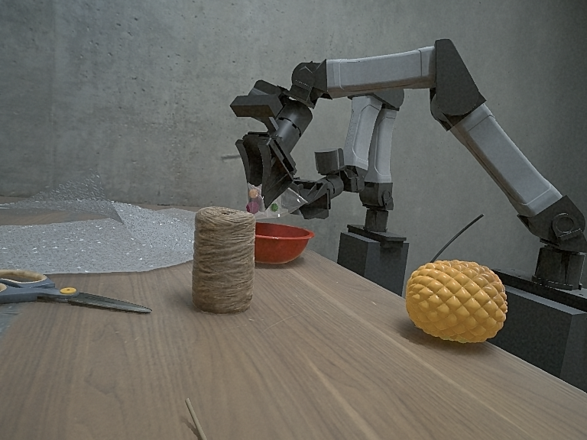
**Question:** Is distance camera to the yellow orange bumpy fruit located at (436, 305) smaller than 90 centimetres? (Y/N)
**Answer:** Y

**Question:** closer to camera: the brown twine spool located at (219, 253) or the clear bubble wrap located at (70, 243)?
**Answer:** The brown twine spool

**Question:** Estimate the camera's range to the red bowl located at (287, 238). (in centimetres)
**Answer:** 61 centimetres

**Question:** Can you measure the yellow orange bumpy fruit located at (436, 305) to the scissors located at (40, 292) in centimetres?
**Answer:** 40 centimetres

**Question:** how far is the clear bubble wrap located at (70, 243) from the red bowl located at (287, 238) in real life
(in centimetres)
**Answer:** 36 centimetres

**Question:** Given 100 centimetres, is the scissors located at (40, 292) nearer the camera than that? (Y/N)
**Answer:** Y

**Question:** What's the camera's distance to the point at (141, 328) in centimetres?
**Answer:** 36 centimetres

